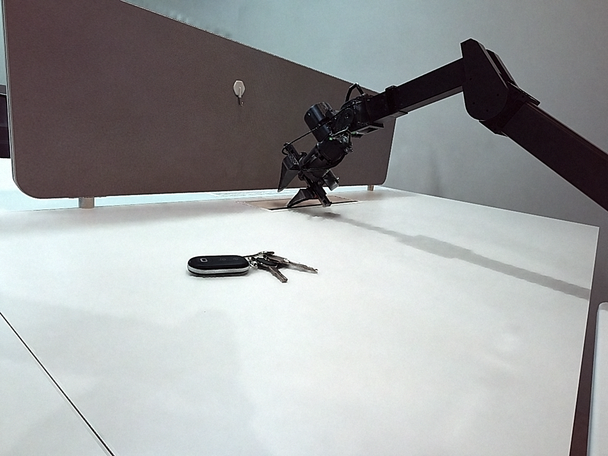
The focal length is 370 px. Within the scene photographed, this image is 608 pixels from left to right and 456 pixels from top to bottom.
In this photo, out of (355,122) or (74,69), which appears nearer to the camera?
(74,69)

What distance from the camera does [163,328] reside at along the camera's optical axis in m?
0.293

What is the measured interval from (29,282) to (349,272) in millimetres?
337

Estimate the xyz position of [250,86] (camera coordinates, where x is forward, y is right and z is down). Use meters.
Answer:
(0.847, -0.122, -0.321)

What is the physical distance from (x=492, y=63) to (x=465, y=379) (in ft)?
1.441

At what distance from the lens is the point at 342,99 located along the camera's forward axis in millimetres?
1133

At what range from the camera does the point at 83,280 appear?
14.25 inches

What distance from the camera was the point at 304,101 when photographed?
3.286 ft

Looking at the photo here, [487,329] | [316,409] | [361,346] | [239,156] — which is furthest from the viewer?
[239,156]

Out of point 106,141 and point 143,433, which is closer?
point 143,433

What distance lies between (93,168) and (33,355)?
46.3 cm

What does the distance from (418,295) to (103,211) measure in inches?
20.49

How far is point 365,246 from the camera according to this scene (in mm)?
609

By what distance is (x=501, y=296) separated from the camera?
1.492ft

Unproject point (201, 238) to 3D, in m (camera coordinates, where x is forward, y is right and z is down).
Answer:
(0.545, -0.150, 0.015)

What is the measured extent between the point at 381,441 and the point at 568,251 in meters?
0.745

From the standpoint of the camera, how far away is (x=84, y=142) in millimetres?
611

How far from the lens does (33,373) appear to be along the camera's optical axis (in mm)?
227

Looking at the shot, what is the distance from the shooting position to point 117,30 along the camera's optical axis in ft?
1.999

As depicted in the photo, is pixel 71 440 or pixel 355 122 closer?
pixel 71 440

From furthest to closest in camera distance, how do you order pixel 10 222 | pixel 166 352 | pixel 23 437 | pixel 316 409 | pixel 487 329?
pixel 10 222 > pixel 487 329 > pixel 166 352 > pixel 316 409 > pixel 23 437

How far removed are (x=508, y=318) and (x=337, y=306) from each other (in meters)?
0.181

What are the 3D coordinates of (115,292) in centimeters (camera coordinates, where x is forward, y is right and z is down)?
(34.4, -17.3, 5.9)
